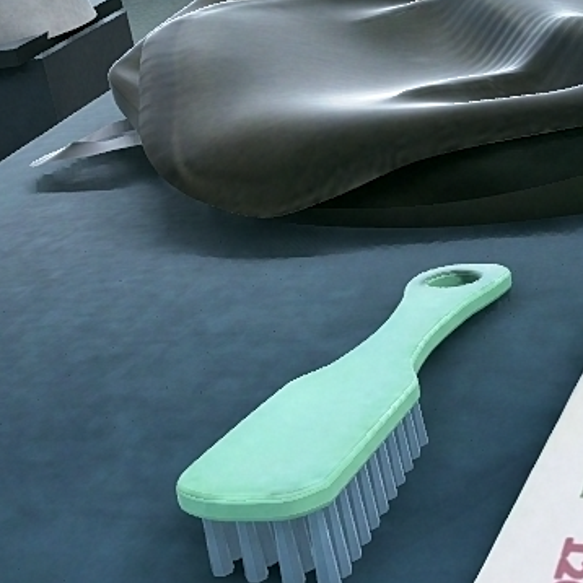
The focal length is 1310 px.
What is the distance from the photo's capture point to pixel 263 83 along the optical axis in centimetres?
51.8

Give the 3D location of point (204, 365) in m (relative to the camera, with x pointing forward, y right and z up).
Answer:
(0.377, -0.025, -0.021)

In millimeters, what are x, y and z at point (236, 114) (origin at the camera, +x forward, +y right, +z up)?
(487, -20, 66)

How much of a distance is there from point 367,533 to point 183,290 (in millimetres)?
172

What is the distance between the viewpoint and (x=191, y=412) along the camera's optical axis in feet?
1.152

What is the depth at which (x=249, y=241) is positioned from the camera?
0.466m

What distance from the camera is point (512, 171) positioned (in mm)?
426

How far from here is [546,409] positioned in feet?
1.045

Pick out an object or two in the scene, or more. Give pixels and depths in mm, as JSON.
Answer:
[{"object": "mint green brush", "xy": [334, 429], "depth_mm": 282}, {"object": "black backpack", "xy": [398, 39], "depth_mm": 606}]

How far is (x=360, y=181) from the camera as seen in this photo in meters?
0.433

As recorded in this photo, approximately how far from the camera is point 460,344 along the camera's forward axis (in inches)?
14.16

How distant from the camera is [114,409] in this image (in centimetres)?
36.1

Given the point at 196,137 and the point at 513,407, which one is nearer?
the point at 513,407

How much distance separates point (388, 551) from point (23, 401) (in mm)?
143

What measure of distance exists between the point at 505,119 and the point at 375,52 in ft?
0.589

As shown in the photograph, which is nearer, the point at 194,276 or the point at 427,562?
the point at 427,562

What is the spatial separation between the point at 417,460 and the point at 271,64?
27.3 cm
